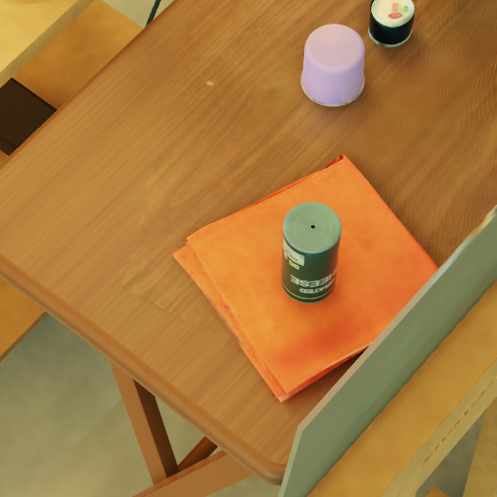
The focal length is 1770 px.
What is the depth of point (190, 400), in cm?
124.3
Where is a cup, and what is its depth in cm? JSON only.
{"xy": [329, 49], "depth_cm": 132.7}
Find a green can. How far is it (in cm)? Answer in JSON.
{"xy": [303, 265], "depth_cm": 121.7}
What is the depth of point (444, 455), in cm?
142.0
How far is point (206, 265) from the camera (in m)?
1.285
